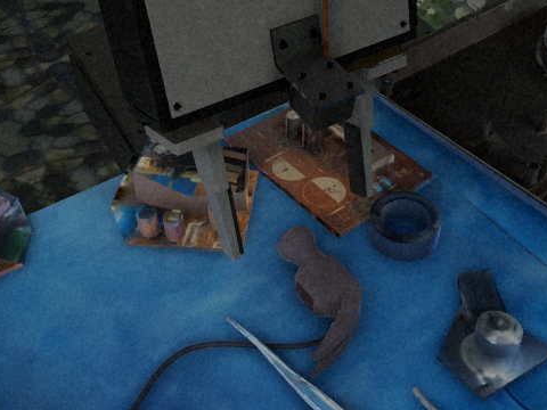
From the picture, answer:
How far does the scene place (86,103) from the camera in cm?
119.5

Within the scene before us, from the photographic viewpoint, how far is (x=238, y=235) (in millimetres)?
408

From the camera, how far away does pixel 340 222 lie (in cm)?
55.2

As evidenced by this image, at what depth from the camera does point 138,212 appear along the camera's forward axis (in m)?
0.535

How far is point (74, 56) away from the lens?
1.154 m

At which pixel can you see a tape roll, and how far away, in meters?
[406,249], 0.522 meters

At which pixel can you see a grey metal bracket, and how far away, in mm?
(484, 330), 469 mm

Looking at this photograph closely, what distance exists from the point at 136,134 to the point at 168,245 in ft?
1.588

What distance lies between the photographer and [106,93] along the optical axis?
1060mm

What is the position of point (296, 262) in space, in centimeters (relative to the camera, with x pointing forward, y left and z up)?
(51.3, -1.6, -3.9)

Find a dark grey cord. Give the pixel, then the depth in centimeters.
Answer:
(140,396), 45.3 centimeters

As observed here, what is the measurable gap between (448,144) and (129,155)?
0.567 m

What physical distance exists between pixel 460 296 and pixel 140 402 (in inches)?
8.56

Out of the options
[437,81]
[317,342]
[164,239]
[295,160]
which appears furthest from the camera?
[437,81]

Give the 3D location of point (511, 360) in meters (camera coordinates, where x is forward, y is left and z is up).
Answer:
(0.468, -0.146, -0.096)

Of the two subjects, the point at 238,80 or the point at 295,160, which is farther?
the point at 295,160

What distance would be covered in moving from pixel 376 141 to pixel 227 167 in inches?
4.91

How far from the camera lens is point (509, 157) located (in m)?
0.583

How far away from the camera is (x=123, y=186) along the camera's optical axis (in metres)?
0.583

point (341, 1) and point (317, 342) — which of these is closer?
point (341, 1)
